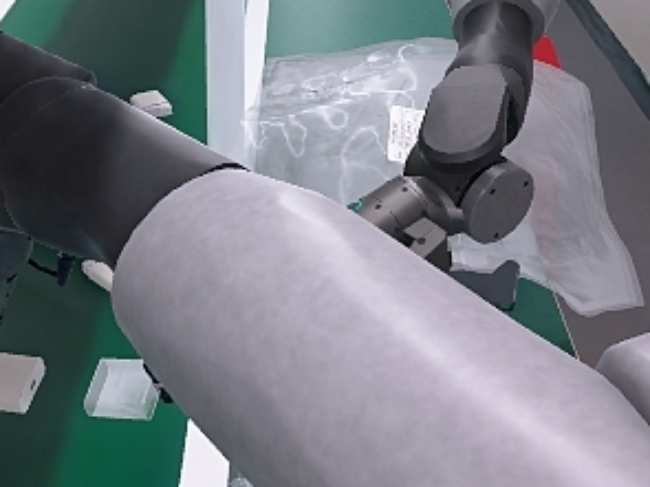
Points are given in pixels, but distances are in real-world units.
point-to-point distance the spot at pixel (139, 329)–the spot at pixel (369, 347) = 9 centimetres
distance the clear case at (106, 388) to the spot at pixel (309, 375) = 39 centimetres
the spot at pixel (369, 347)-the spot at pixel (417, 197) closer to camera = The spot at pixel (369, 347)
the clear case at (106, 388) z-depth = 61 centimetres
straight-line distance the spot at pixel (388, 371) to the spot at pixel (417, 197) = 42 centimetres
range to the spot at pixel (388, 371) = 24 centimetres
